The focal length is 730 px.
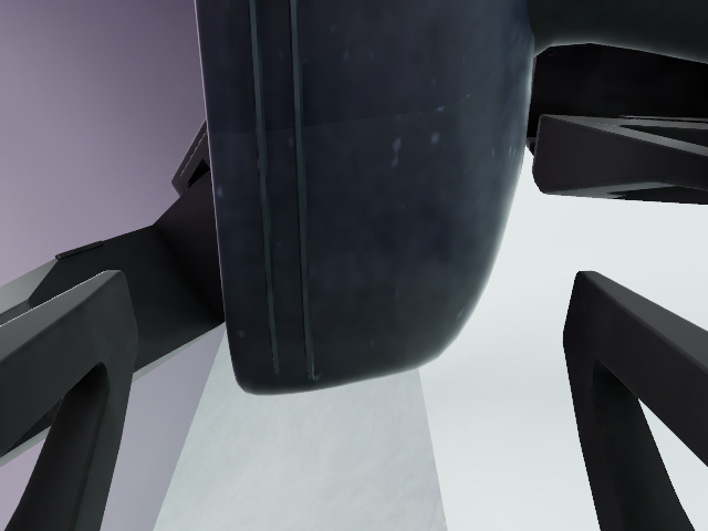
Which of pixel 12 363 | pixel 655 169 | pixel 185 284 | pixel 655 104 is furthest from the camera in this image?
pixel 185 284

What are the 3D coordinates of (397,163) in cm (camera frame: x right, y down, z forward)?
(0.7, -1.6, 11.2)

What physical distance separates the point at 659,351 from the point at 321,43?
6.1 centimetres

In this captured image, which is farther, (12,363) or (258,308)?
(258,308)

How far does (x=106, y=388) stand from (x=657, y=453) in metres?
0.077

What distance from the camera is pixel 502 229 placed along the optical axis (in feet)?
0.413

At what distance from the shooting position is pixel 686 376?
0.252 feet

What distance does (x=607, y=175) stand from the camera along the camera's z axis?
16.2 centimetres

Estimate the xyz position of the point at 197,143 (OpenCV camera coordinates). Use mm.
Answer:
(-99, -77, 464)

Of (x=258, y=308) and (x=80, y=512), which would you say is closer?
(x=80, y=512)

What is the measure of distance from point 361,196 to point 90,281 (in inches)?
1.65

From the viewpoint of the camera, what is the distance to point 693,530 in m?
0.093

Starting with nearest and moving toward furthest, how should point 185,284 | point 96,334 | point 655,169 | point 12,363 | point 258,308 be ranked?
point 12,363
point 96,334
point 258,308
point 655,169
point 185,284

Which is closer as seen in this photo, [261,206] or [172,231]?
[261,206]

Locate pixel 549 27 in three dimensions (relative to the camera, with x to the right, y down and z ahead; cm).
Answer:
(3.2, -3.8, 11.8)

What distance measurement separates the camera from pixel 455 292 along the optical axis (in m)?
0.123

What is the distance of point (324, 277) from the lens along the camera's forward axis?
11.9 centimetres

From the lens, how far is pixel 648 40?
0.122 m

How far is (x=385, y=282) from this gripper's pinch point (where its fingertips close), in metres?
0.008

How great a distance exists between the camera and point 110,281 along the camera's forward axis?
105 millimetres

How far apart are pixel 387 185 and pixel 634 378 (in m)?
0.046

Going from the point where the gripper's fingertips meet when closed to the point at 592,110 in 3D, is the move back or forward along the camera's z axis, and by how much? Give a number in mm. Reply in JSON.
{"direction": "forward", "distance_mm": 94}

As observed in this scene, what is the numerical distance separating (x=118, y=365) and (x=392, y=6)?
0.065 meters

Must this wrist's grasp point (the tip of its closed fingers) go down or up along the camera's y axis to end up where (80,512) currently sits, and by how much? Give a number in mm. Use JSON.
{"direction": "down", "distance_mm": 26}

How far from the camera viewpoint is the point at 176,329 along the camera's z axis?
0.476 metres

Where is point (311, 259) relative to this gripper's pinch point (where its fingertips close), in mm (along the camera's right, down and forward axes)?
(-6, -7, 2)
